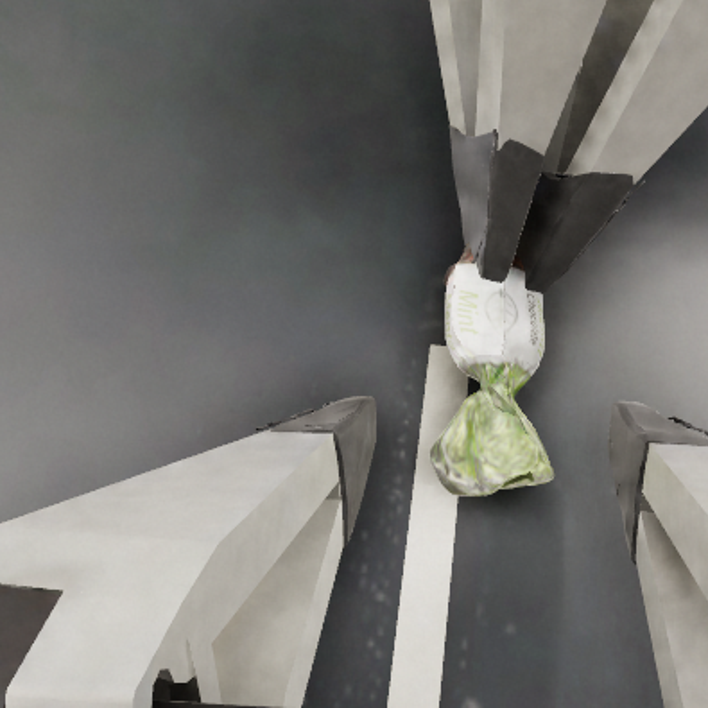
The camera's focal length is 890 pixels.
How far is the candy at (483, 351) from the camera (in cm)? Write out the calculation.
Physical size ≈ 4.1 cm
Endpoints: (479, 276), (492, 492)
Size in pixels = √((492 − 479)² + (492 − 276)²) = 216 px
Distance = focal length × physical size ÷ size in pixels = 890 × 4.1 ÷ 216 = 16.9 cm
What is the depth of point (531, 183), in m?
0.16
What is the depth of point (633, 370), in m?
0.19
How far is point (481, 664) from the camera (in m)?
0.15
